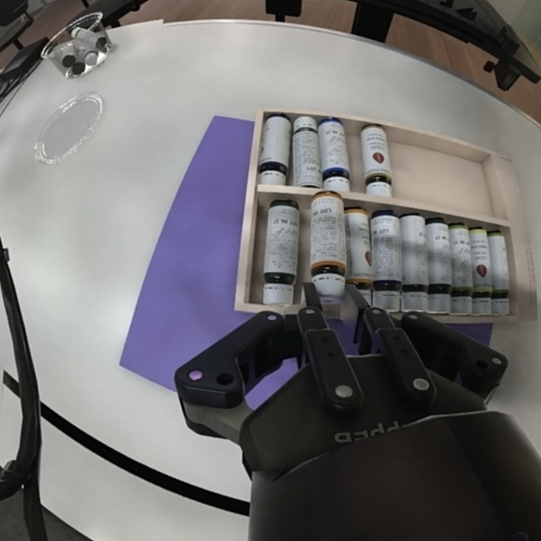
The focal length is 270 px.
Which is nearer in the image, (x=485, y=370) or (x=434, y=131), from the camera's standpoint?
(x=485, y=370)

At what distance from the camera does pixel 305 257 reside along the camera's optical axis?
211 millimetres

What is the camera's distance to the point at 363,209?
0.195 metres

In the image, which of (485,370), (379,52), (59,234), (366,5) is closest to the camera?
(485,370)

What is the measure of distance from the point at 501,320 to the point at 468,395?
6.60 inches

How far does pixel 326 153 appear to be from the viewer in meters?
0.207

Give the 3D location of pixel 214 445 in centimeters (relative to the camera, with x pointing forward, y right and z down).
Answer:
(19.1, -4.6, 14.6)

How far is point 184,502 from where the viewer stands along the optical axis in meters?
0.177

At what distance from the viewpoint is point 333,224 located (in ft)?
0.565

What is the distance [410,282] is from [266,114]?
0.613 feet

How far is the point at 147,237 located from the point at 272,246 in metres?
0.118

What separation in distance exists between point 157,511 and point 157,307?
0.680 ft

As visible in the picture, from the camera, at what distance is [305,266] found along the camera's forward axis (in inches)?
8.26

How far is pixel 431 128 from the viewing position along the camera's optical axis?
0.242 meters

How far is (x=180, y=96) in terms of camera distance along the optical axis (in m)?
0.259

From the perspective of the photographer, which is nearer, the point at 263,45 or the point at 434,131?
the point at 434,131

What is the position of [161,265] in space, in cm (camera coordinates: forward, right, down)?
(21.8, -9.2, -0.5)
